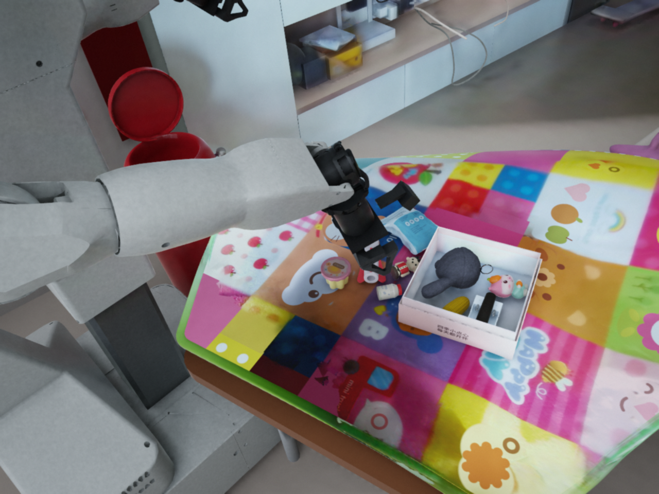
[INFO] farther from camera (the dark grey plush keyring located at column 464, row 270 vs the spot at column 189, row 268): The spot at column 189, row 268.
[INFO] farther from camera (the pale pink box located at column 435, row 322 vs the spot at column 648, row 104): The spot at column 648, row 104.
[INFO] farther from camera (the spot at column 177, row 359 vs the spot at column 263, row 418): The spot at column 177, row 359.
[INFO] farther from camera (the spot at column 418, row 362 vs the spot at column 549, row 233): The spot at column 549, row 233.
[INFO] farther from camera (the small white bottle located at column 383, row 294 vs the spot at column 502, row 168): The spot at column 502, row 168.
